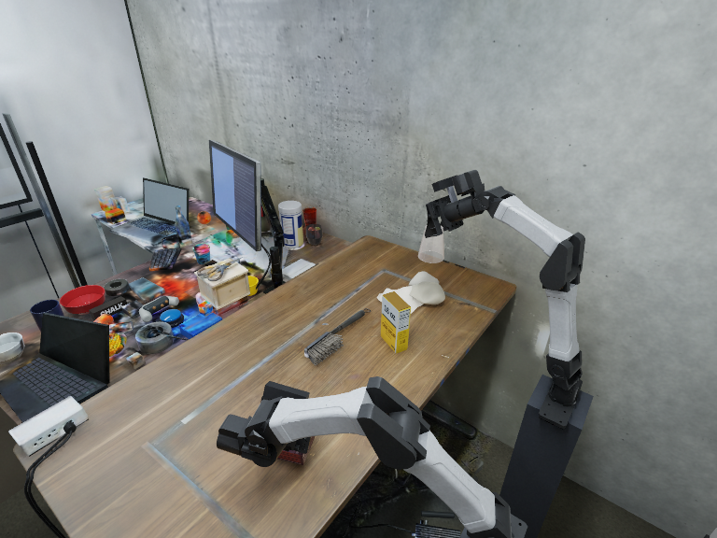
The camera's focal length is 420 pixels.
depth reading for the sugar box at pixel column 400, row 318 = 1.26 meters
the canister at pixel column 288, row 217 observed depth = 2.00 meters
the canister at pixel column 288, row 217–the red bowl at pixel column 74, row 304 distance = 0.93 meters
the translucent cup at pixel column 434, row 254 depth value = 1.33 meters
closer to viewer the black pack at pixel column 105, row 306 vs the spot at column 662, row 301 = The spot at column 662, row 301
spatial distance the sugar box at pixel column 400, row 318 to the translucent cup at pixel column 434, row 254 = 0.23 meters
